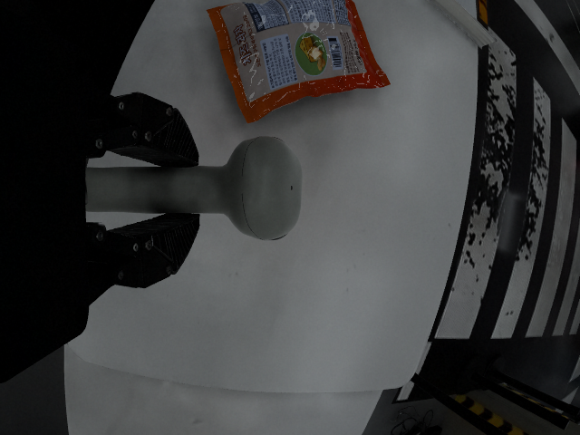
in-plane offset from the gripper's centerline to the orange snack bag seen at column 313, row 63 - 3 inches to the right; 6 inches up
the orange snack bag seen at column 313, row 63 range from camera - 13 inches
